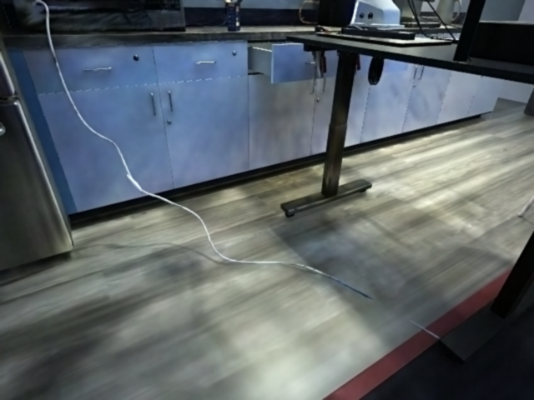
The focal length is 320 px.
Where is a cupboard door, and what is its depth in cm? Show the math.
Position in the image: (217, 123)
Edges: (202, 80), (212, 179)
Apparent size = sqrt((212 - 202)**2 + (179 - 80)**2) = 100 px
Actual size ~ 55.8 cm
Depth = focal length * actual size / apparent size = 320 * 55.8 / 100 = 178.6 cm
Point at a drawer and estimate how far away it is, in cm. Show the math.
Position in the image: (189, 66)
Edges: (154, 63), (247, 58)
Apparent size = sqrt((247 - 154)**2 + (63 - 58)**2) = 93 px
Actual size ~ 48.1 cm
Depth = focal length * actual size / apparent size = 320 * 48.1 / 93 = 165.5 cm
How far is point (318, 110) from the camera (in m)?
2.100
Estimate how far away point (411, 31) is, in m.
2.212
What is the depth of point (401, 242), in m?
1.566
